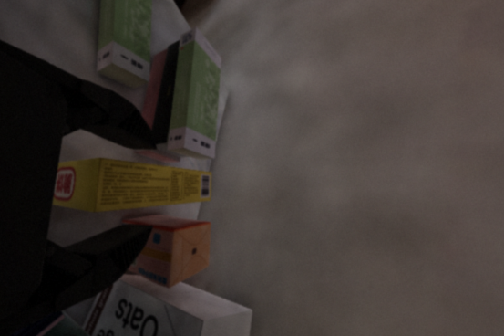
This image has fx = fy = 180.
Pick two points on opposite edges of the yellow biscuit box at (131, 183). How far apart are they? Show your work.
Actual size ≈ 4.2 cm
Edges: (131, 161), (131, 209)
Size in pixels = 209 − 161 = 48 px
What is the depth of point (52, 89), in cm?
6.5
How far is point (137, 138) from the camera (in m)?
0.139
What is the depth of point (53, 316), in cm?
13.8
